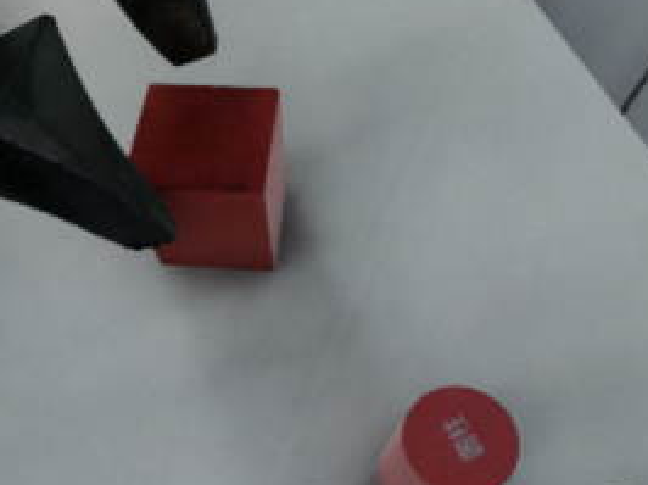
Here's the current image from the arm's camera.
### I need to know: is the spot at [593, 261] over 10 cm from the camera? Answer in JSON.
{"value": true}

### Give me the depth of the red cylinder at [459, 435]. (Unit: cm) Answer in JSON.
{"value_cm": 11.9}

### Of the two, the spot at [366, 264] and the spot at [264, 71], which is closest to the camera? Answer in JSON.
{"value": "spot at [366, 264]"}

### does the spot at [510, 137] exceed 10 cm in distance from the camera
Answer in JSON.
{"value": true}

